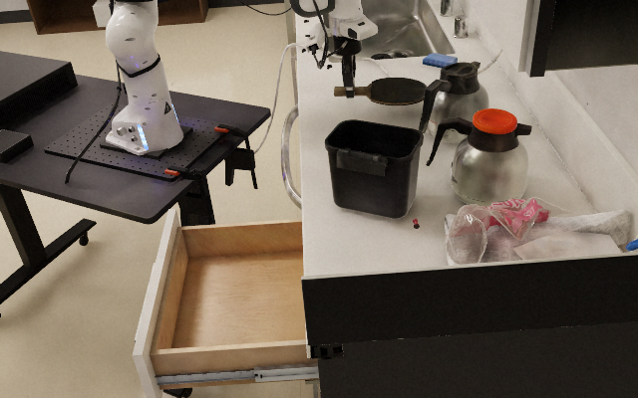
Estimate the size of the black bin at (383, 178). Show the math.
True span ≈ 19.5 cm
Edge pixels: (363, 212), (377, 123)
Span in pixels = sqrt((377 - 363)^2 + (212 - 123)^2) = 90 px
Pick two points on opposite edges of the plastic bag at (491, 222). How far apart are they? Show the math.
True span ≈ 19.5 cm
Edge pixels: (446, 247), (538, 198)
Span in pixels = sqrt((538 - 446)^2 + (247 - 198)^2) = 104 px
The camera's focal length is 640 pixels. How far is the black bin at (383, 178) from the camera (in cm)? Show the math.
Distance from the camera = focal length * true span / span in pixels = 640 * 19.5 / 90 = 138.7 cm
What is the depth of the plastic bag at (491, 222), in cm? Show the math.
Distance from the camera = focal length * true span / span in pixels = 640 * 19.5 / 104 = 120.0 cm
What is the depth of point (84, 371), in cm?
220.1
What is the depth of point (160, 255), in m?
1.386
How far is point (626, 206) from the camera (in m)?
1.216
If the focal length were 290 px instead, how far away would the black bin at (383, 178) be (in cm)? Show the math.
Distance from the camera = focal length * true span / span in pixels = 290 * 19.5 / 90 = 62.8 cm
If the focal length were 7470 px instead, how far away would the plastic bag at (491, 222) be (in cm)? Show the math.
Distance from the camera = focal length * true span / span in pixels = 7470 * 19.5 / 104 = 1400.6 cm
